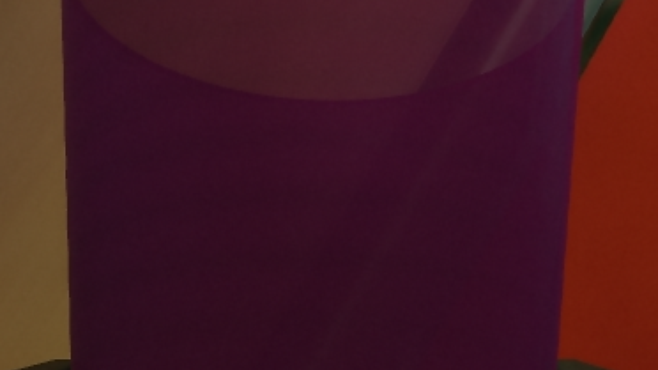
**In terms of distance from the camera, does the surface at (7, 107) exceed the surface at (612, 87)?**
no

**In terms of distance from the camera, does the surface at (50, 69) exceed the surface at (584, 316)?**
no

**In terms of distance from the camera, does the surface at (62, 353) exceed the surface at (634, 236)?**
no

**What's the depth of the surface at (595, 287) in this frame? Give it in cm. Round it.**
73 centimetres

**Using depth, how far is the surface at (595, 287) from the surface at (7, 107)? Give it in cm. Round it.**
43 centimetres

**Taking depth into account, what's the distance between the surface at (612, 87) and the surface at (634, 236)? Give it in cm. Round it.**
11 centimetres

